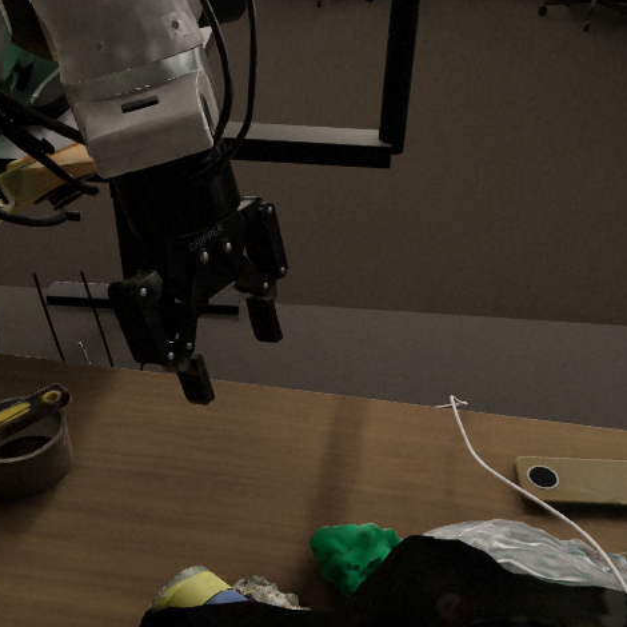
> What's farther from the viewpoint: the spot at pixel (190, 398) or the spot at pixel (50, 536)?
spot at pixel (50, 536)
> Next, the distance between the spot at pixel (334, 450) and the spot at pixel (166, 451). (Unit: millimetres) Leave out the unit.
164
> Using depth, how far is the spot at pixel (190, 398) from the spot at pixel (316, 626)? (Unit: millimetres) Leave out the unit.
171
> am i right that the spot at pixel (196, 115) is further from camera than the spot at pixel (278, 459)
no
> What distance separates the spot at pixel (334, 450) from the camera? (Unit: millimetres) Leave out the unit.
760
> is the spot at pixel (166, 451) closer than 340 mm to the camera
no
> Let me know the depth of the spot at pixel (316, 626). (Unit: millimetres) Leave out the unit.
474
